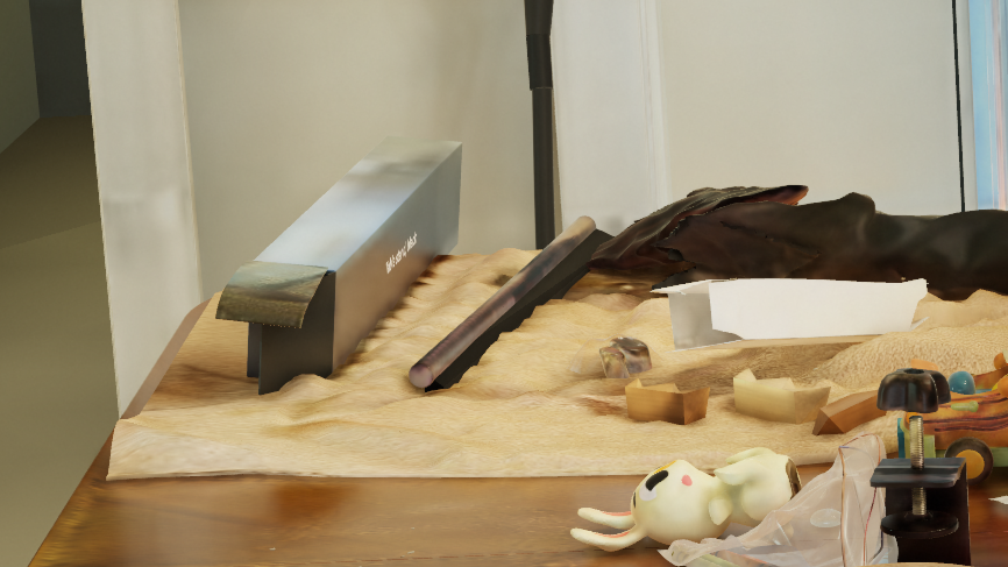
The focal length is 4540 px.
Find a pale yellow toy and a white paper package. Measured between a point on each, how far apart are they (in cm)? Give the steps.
Pale yellow toy: pixel (684, 494), depth ≈ 262.4 cm
White paper package: pixel (762, 309), depth ≈ 292.4 cm
Difference in the image plane ≈ 12.8 cm
Depth difference = 292.4 - 262.4 = 30.0 cm
Straight-line distance = sqrt(difference in the image plane^2 + depth difference^2) = sqrt(12.8^2 + 30.0^2) = 32.6 cm
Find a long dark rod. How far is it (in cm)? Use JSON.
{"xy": [531, 293], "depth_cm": 320.6}
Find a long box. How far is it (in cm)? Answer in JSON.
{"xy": [293, 333], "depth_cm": 303.0}
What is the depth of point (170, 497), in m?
2.831
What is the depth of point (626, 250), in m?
3.274
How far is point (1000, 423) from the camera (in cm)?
271.8
